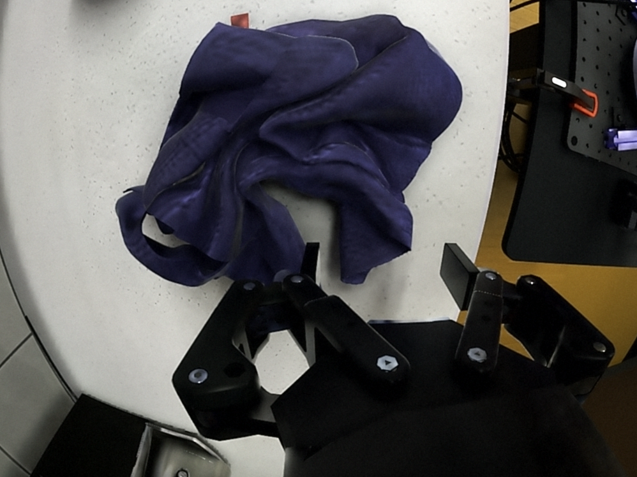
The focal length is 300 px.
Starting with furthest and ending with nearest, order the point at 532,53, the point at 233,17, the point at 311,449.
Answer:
the point at 532,53 > the point at 233,17 > the point at 311,449

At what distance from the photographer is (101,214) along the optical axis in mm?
241

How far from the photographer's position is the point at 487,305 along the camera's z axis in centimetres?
8.9

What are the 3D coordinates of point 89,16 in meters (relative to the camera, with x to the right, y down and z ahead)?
(-0.217, -0.198, 0.165)

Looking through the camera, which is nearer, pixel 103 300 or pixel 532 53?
pixel 103 300

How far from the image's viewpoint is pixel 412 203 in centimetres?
22.1

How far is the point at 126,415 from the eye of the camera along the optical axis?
0.371m

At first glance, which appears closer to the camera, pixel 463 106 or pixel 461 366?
pixel 461 366

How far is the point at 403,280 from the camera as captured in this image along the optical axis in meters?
0.247

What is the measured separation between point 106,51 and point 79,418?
21.12 inches

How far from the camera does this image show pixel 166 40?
0.179 meters

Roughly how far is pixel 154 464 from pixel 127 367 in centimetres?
17.7

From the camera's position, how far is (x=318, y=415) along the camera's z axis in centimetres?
6.3

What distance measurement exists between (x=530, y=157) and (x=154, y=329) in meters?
0.460

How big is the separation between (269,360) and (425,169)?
0.238 metres

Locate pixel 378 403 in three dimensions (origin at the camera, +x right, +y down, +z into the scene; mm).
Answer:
(14, 41, 65)

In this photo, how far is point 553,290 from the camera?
98 mm
